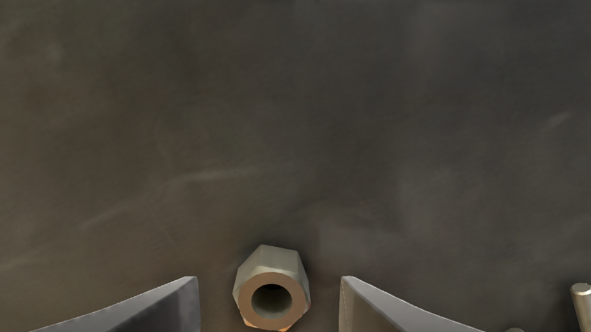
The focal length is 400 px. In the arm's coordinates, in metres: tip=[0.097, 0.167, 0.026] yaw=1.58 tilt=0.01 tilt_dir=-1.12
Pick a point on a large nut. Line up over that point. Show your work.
Large nut: at (264, 309)
Spot straight below the gripper: (272, 264)
Gap right in the image ≈ -0.001 m
Gap up in the image ≈ -0.007 m
Image right, in the arm's axes = (cos(yaw), sin(yaw)) = (cos(1.58), sin(1.58)) = (-0.009, 1.000)
Image up, in the arm's axes = (-sin(yaw), cos(yaw)) = (-1.000, -0.009)
Move = gap right · image right + gap up · image up = -0.001 · (-0.009, 1.000) + (-0.007) · (-1.000, -0.009) = (0.007, -0.001) m
Target = tip + move = (0.097, 0.167) + (0.007, -0.001) = (0.104, 0.166) m
Length of the move = √(0.007² + (-0.001)²) = 0.007 m
Lined up before the move (within 0.02 m)? 0.007 < 0.02, so yes
